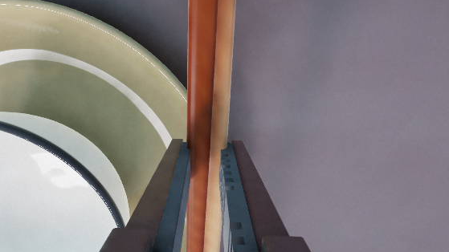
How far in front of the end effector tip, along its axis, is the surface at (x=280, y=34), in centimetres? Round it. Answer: around 7 centimetres
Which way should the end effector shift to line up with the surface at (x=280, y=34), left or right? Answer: right
